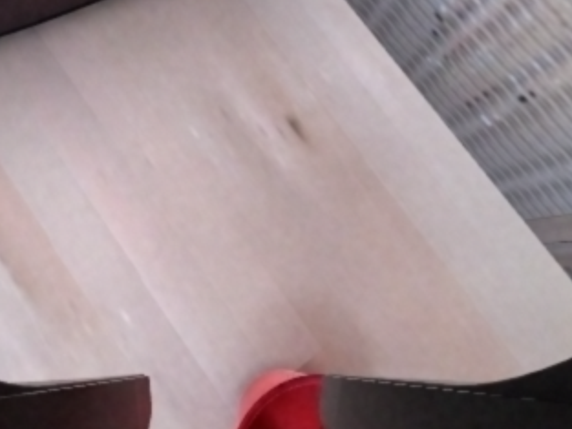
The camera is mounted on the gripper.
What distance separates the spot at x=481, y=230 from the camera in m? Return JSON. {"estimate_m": 0.315}
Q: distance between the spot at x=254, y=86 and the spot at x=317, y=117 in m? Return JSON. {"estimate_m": 0.047}
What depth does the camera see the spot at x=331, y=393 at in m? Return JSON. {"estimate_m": 0.100}
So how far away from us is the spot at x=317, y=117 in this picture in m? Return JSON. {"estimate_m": 0.301}
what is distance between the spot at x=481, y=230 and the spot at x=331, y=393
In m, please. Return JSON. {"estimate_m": 0.246}
